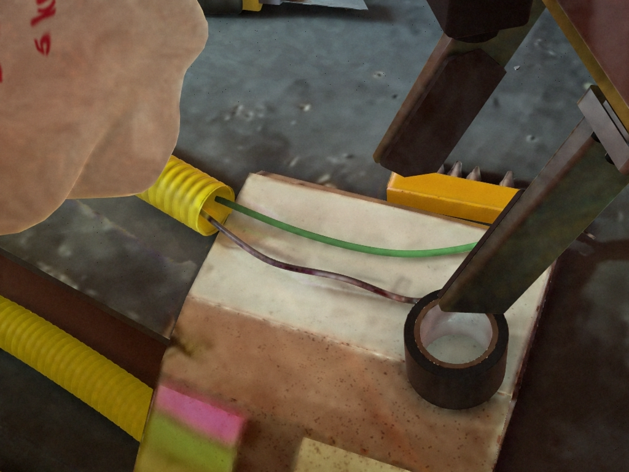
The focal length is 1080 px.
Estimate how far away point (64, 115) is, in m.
0.29
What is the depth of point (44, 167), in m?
0.30
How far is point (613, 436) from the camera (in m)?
0.42
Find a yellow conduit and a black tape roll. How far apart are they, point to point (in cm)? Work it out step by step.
Yellow conduit: at (34, 348), depth ≈ 54.1 cm
Black tape roll: at (449, 393), depth ≈ 41.3 cm
Gap across the image ≈ 19.2 cm
Depth gap = 54.1 - 41.3 = 12.8 cm
Distance = √(gap across the image² + depth gap²) = √(19.2² + 12.8²) = 23.1 cm
